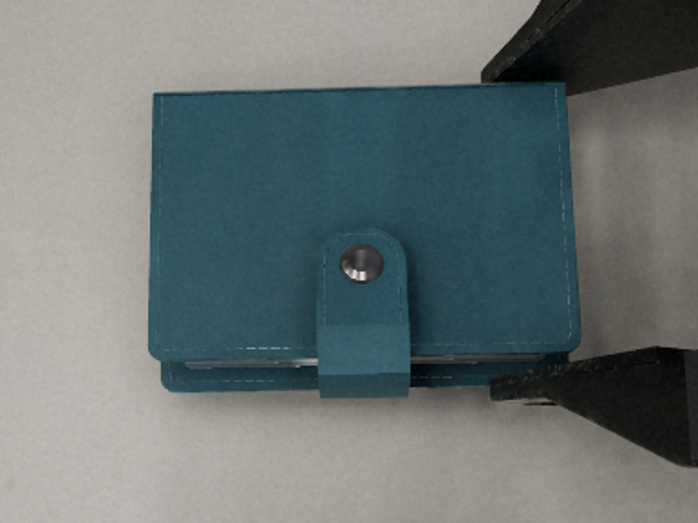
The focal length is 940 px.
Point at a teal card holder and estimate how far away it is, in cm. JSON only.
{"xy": [396, 214], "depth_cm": 23.5}
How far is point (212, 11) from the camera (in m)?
0.29
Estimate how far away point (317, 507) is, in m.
0.26
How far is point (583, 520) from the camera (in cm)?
26.0
